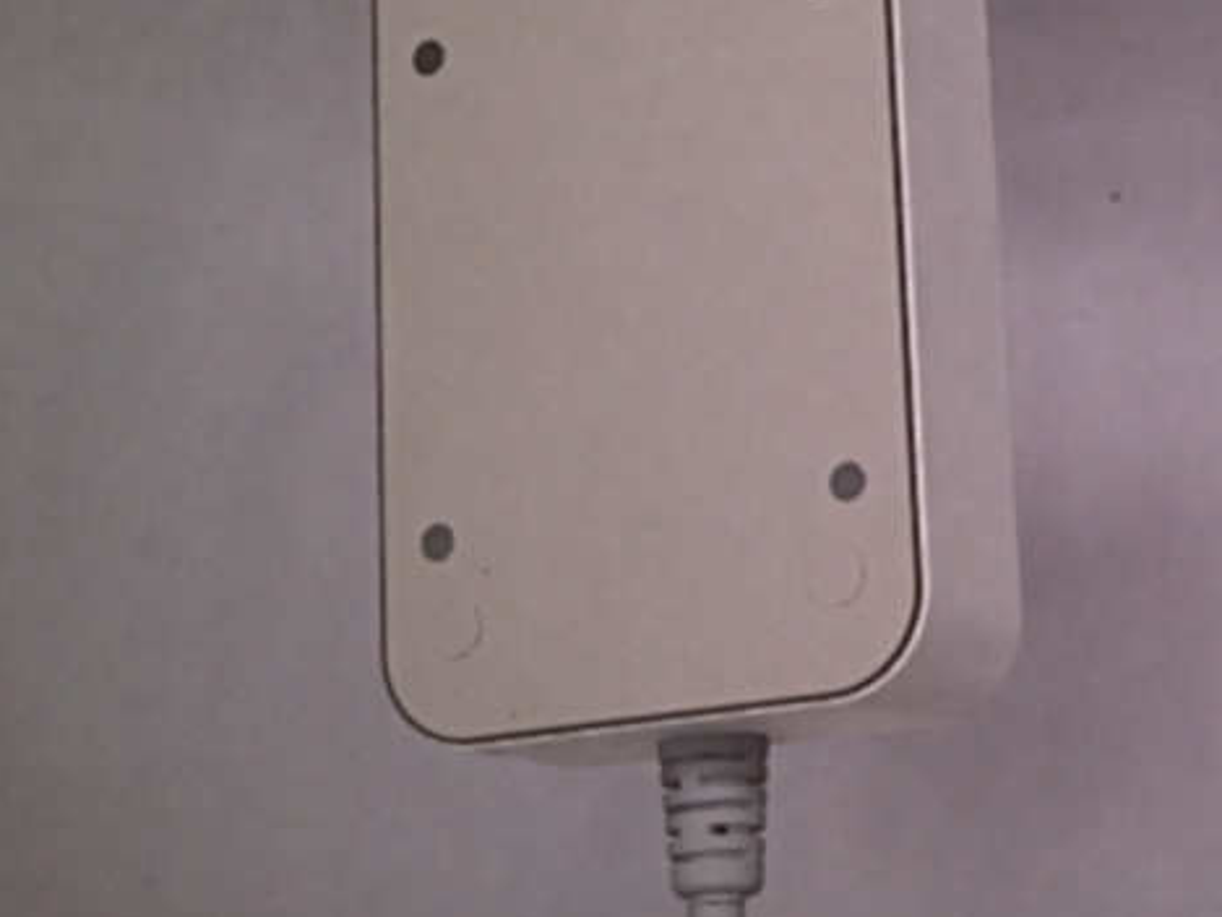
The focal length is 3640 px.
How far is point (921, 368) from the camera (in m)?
0.40
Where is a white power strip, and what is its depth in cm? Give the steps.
Position in the image: (788, 1)
Edge pixels: (375, 213), (997, 204)
Size in the image = √((997 − 375)² + (213 − 204)²) = 622 px
True size ≈ 7.3 cm
Depth = focal length × true size ÷ size in the image = 3640 × 7.3 ÷ 622 = 42.7 cm
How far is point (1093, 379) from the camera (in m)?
0.61
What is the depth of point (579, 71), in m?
0.42
